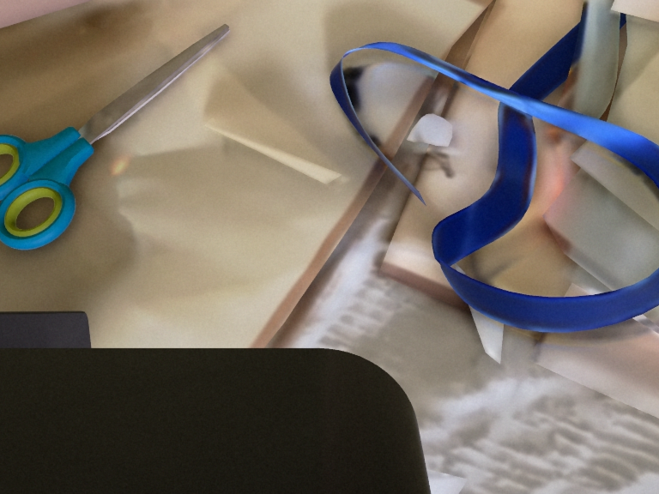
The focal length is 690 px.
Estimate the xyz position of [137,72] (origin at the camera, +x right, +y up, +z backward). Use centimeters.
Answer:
(-9.9, 9.0, -36.2)

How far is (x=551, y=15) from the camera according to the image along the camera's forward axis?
367 mm

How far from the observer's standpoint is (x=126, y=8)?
37.8 centimetres

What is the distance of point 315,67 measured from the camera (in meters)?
0.358

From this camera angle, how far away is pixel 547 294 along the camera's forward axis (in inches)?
12.33

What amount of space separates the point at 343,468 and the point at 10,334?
0.078 m

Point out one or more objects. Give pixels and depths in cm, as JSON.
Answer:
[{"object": "blue scissors", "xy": [45, 177], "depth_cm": 33.2}, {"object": "cream paper offcut", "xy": [331, 175], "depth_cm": 33.0}]

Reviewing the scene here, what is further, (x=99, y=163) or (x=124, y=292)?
(x=99, y=163)

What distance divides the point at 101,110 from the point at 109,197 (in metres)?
0.046

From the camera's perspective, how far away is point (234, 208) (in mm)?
330

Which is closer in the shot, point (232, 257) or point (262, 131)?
point (232, 257)

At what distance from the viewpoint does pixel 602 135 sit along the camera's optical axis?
12.63 inches

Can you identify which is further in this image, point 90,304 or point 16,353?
point 90,304

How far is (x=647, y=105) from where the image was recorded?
1.093 ft

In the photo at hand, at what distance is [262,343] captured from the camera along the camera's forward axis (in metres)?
0.304

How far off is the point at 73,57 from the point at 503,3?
0.755 ft

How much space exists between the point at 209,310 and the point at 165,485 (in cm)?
28.6

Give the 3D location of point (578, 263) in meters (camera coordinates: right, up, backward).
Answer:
(0.113, -0.008, -0.312)
